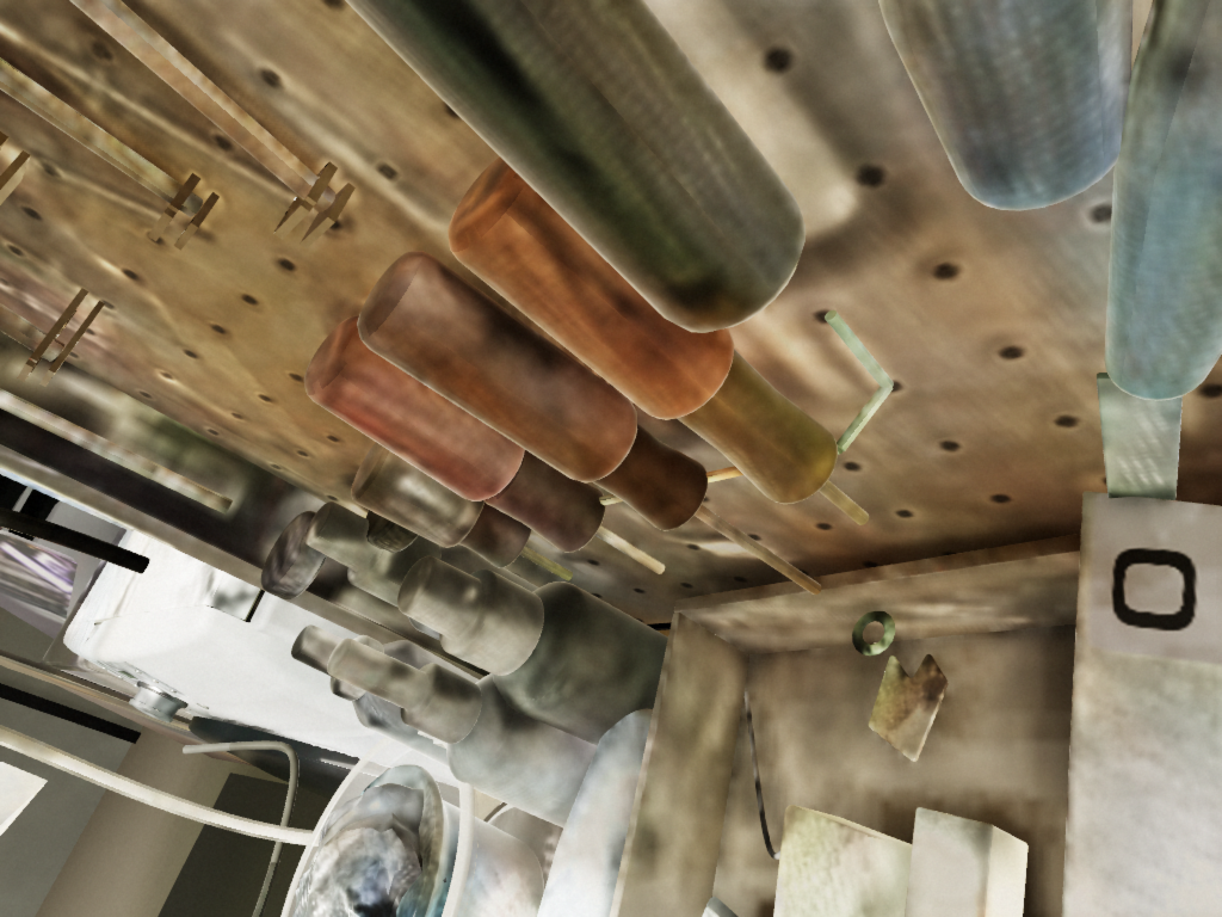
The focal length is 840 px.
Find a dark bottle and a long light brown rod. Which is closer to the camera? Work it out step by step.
Dark bottle: pixel (575, 637), depth ≈ 28.0 cm
Long light brown rod: pixel (184, 77), depth ≈ 14.9 cm
Depths: 14.9 < 28.0
Answer: long light brown rod
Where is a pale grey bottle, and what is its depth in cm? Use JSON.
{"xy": [492, 759], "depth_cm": 28.1}
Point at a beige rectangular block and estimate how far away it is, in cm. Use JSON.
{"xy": [840, 873], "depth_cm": 20.3}
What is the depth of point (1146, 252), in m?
0.110
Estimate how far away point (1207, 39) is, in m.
0.086
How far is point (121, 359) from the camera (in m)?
0.279
